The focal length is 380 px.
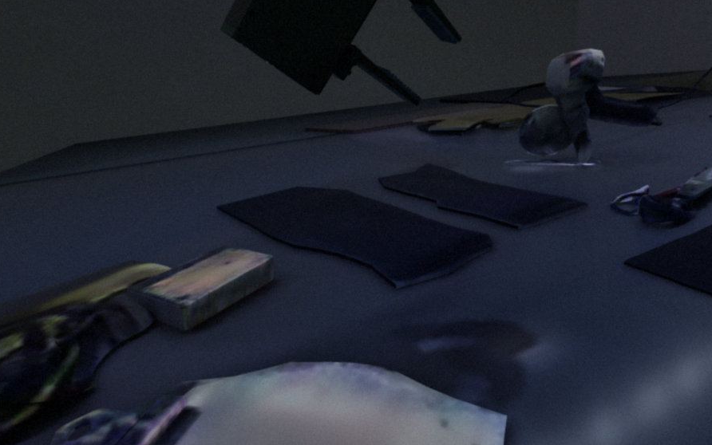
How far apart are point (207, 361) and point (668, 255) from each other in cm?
43.2

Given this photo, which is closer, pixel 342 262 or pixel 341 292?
pixel 341 292

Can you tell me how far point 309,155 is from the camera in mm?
1195

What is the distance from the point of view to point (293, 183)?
0.84 m

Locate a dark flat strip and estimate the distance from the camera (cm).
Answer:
[516, 203], 55.3 cm

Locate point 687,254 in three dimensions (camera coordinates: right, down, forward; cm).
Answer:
(32.3, 3.1, 37.1)

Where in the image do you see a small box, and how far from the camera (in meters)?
(223, 273), 0.385 meters

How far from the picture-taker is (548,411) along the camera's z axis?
22.3 cm

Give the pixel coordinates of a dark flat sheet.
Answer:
[420,242]

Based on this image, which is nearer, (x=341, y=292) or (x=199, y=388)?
(x=199, y=388)

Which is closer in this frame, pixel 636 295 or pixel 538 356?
pixel 538 356

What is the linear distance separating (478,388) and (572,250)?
23.8 cm

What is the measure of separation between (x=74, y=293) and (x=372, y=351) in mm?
315

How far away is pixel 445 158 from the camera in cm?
93.8

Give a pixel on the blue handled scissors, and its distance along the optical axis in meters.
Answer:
[706, 177], 0.550 meters

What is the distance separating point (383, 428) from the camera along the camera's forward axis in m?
0.22

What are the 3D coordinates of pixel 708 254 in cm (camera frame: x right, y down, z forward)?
(34.0, 3.0, 36.7)

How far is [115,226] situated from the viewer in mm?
677

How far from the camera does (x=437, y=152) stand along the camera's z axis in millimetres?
1016

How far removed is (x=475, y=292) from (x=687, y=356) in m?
0.15

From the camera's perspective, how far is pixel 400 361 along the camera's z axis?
27.6 cm
